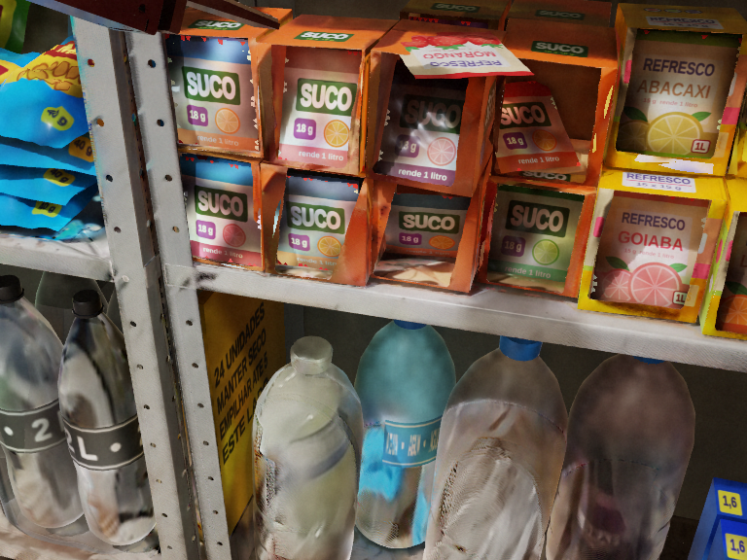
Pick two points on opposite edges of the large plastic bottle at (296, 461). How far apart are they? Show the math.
Physical size ≈ 12.1 cm
Opposite edges: (252, 461), (360, 461)
Apparent size = 360 - 252 = 108 px
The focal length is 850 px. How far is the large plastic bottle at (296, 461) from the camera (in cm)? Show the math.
Depth = focal length × physical size / apparent size = 850 × 12.1 / 108 = 95.2 cm
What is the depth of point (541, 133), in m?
0.717
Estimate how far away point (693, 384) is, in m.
1.067
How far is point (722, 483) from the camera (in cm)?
92.8
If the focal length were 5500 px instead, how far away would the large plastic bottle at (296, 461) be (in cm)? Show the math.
Depth = focal length × physical size / apparent size = 5500 × 12.1 / 108 = 616.2 cm
